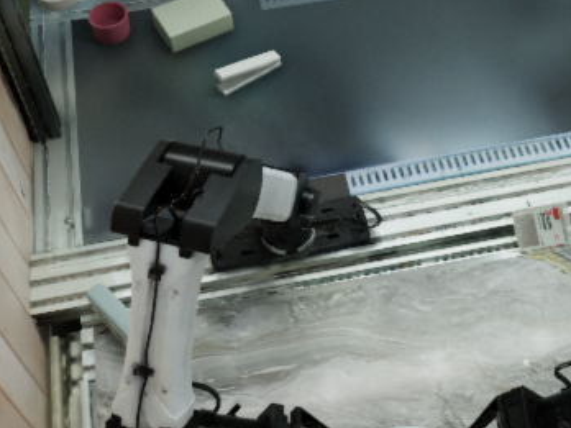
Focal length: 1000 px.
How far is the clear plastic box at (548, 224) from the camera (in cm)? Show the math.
Physical size ~ 7.2 cm
Edge pixels: (515, 231), (570, 221)
Size in pixels = sqrt((570 - 515)**2 + (231 - 221)**2) = 56 px
Distance = focal length * physical size / size in pixels = 1000 * 7.2 / 56 = 128.6 cm
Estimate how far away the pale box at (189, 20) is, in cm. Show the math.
Physical size ~ 10.5 cm
Edge pixels: (159, 32), (226, 6)
Size in pixels = sqrt((226 - 159)**2 + (32 - 6)**2) = 72 px
Distance = focal length * physical size / size in pixels = 1000 * 10.5 / 72 = 145.8 cm
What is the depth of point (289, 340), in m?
1.179
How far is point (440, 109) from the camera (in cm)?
140.0
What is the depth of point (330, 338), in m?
1.179
